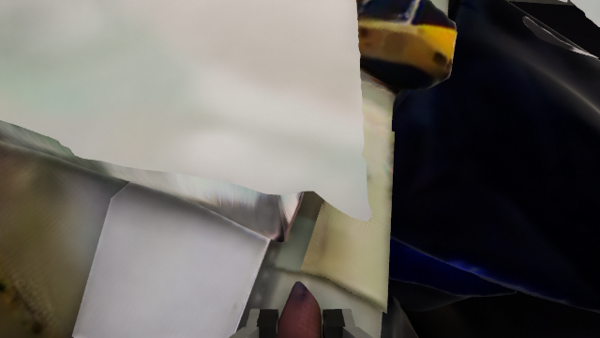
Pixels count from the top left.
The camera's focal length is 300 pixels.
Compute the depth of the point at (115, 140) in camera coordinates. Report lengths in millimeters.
171 millimeters.
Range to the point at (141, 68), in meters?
0.21 meters.
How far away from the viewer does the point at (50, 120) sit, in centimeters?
18 centimeters.
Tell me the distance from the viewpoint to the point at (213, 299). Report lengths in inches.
7 inches.
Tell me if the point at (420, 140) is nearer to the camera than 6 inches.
No.
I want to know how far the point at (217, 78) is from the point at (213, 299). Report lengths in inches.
5 inches.
